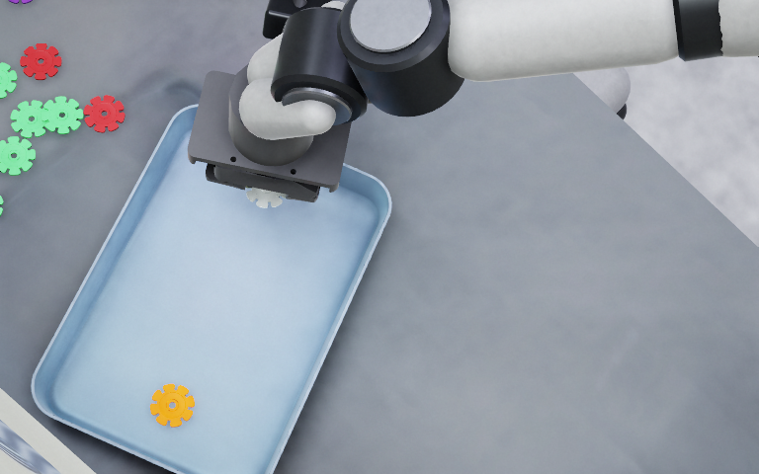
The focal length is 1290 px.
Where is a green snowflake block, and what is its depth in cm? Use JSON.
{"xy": [53, 109], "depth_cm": 101.8}
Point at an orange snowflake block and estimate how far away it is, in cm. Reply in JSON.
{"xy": [181, 407], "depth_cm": 94.9}
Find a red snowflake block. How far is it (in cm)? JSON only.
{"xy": [111, 120], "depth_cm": 102.2}
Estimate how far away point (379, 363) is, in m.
0.982
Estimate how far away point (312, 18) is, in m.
0.748
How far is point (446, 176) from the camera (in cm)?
104.1
